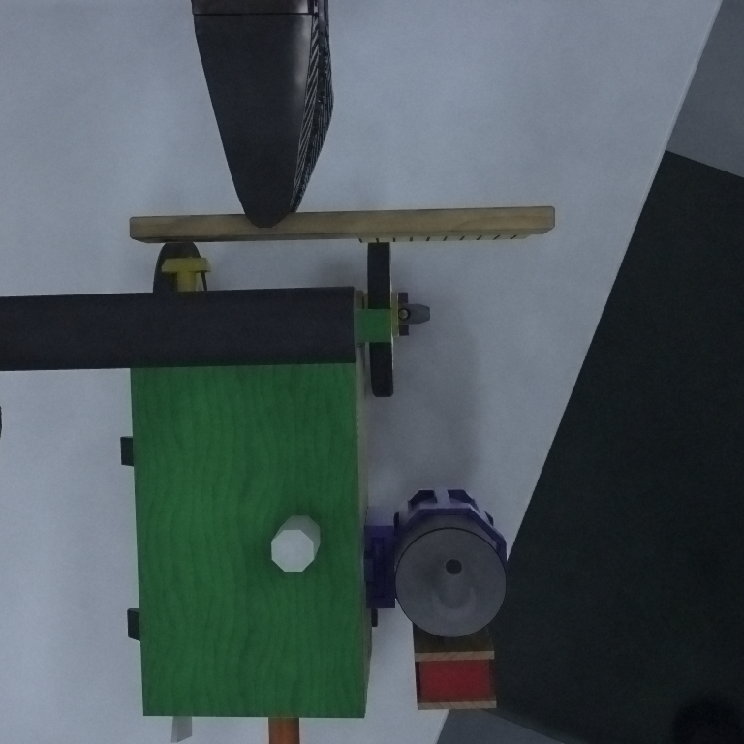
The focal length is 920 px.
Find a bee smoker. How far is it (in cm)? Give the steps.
Pixel: (432, 573)
Opposite edges: (450, 515), (450, 708)
Span in pixels = 708 - 515 = 193 px
Real span ≈ 7.8 cm
Distance from the camera = focal length * real span / span in pixels = 920 * 7.8 / 193 = 37.2 cm
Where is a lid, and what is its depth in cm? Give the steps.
Pixel: (209, 473)
Opposite edges: (136, 545), (360, 539)
Span in pixels = sqrt((360 - 136)^2 + (545 - 539)^2) = 224 px
Real span ≈ 9.2 cm
Distance from the camera = focal length * real span / span in pixels = 920 * 9.2 / 224 = 37.8 cm
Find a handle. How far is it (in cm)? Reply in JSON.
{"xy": [55, 330], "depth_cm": 21.6}
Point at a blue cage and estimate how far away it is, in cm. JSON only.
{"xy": [392, 533], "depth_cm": 39.4}
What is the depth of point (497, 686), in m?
0.961
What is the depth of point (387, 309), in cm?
38.6
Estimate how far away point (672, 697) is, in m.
0.945
